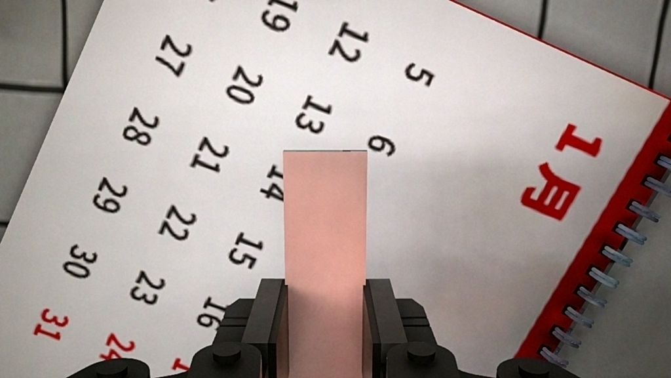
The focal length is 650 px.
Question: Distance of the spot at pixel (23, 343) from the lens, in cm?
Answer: Depth: 22.4 cm.

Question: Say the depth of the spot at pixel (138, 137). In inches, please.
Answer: Estimated at 8.1 in.

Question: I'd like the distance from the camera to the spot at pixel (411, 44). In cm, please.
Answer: I'd estimate 19.9 cm.

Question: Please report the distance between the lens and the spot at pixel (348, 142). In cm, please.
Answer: Somewhere near 20.7 cm.

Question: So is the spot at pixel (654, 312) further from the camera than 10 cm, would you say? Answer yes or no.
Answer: yes

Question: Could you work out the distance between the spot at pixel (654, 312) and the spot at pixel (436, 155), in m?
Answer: roughly 0.081 m

